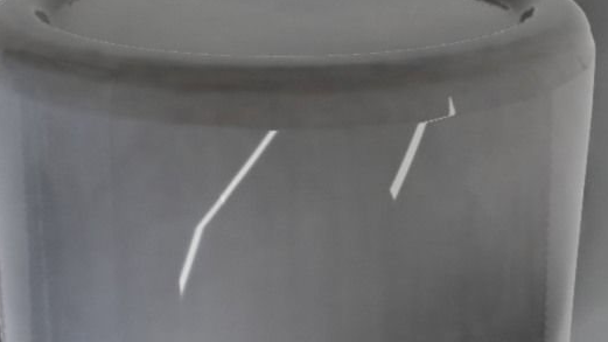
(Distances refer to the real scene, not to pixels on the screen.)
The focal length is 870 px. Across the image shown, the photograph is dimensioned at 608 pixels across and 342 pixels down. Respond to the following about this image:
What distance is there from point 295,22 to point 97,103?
0.030 metres

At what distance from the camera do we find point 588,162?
0.520 ft

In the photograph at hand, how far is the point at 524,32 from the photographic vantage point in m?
0.089

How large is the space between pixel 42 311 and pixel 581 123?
6.1 centimetres

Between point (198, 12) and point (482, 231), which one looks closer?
point (482, 231)

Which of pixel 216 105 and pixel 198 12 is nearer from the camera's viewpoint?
pixel 216 105

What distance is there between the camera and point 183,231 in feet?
0.262

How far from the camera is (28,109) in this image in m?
0.084

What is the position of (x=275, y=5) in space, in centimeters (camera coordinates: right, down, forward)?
(-0.3, -2.1, 11.0)

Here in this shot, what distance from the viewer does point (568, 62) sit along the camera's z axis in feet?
0.294

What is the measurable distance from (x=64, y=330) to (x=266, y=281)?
0.080 feet

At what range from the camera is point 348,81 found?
0.076 m

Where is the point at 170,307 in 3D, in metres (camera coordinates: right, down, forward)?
(-0.013, 0.013, 0.083)

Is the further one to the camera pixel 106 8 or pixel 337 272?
pixel 106 8

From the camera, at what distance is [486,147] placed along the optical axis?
8.2 centimetres

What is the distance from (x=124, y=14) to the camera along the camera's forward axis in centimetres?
10.5

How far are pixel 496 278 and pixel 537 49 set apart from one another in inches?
0.91
